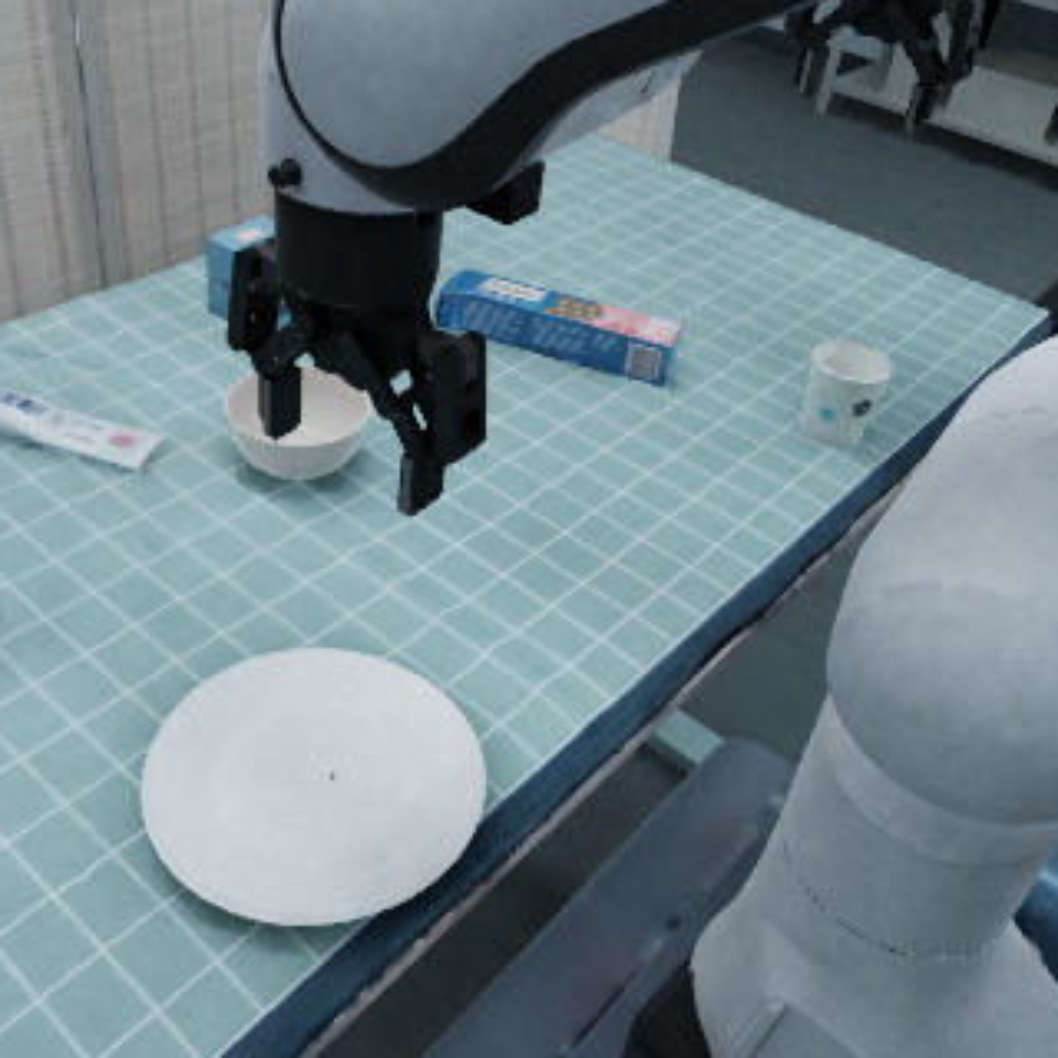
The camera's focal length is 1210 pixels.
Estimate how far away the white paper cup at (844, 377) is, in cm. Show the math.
Actual span ≈ 10.0 cm
Opposite edges: (813, 440), (862, 343)
Span in the image = sqrt((862 - 813)^2 + (440 - 343)^2) = 109 px
Distance from the camera = focal length * actual span / span in the image = 1210 * 10.0 / 109 = 111.0 cm
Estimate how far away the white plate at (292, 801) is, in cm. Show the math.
Actual span ≈ 20.4 cm
Opposite edges: (142, 786), (485, 786)
Span in the image = 485 - 142 = 343 px
Distance from the camera = focal length * actual span / span in the image = 1210 * 20.4 / 343 = 72.0 cm
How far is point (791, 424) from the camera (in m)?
1.13
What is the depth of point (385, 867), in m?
0.69
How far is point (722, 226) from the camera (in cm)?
148.0
